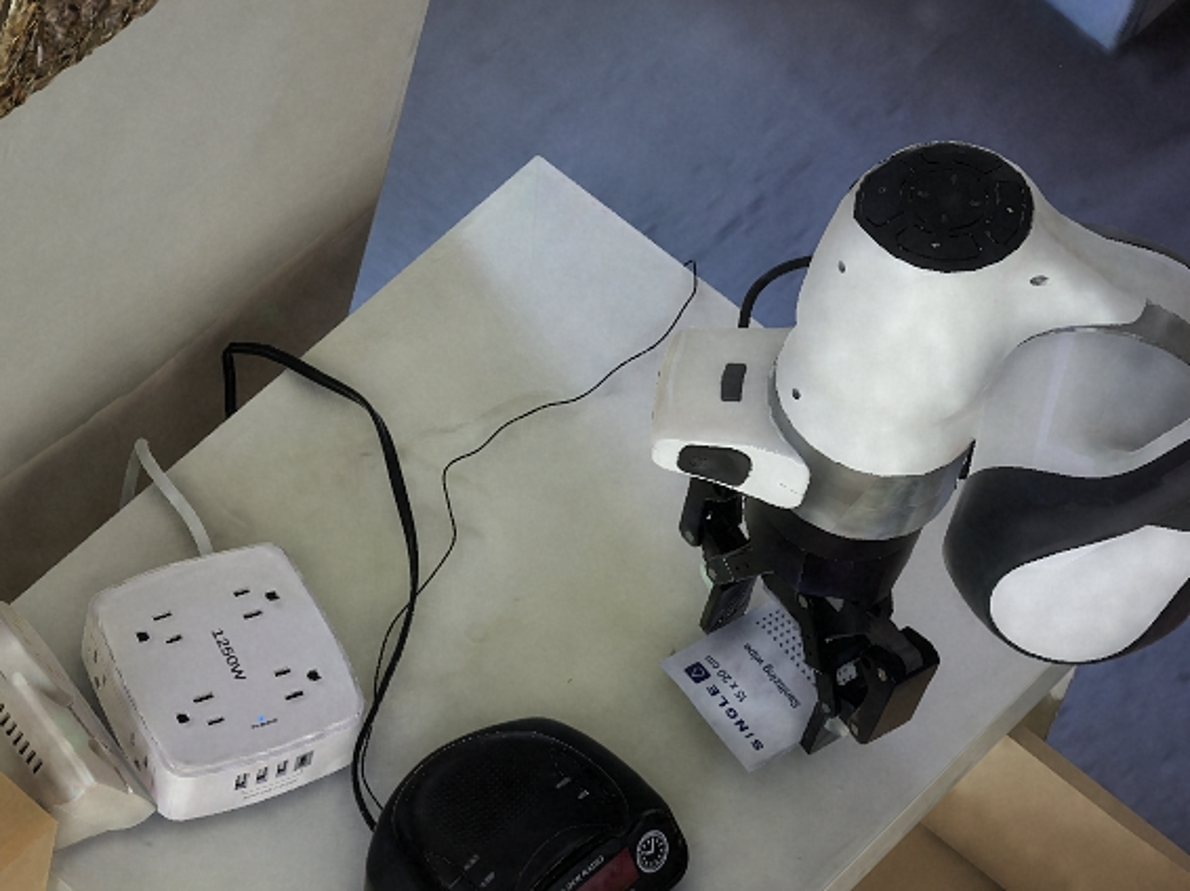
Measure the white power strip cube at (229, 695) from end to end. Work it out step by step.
Real size ≈ 11.3 cm
Opposite edges: (177, 563), (270, 796)
Size in pixels = sqrt((270 - 177)^2 + (796 - 563)^2) = 251 px
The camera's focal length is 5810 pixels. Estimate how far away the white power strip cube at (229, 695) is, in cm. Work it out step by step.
Depth = focal length * real size / size in pixels = 5810 * 11.3 / 251 = 261.6 cm
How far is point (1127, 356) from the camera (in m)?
2.339
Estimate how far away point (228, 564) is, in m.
2.590
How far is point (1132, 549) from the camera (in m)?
2.285
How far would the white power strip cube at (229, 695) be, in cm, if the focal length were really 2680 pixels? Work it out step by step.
Depth = focal length * real size / size in pixels = 2680 * 11.3 / 251 = 120.7 cm
